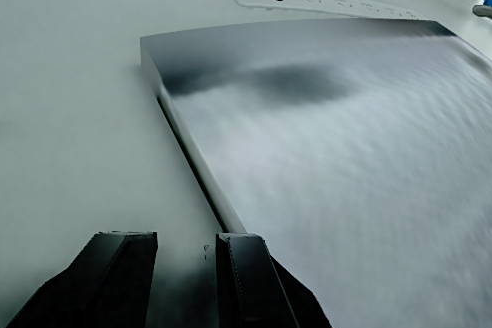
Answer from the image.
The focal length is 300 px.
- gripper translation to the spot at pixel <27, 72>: Left: 4.0 inches, up: 2.4 inches and forward: 3.1 inches
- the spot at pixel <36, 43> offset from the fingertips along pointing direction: 4.2 inches
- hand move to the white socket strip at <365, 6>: Right: 7.5 inches, up: 6.1 inches and forward: 9.0 inches
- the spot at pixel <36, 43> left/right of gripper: Left
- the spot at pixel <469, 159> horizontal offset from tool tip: Right: 5.2 inches
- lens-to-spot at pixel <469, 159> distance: 4.2 inches
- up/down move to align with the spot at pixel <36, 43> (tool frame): Up: 3.3 inches
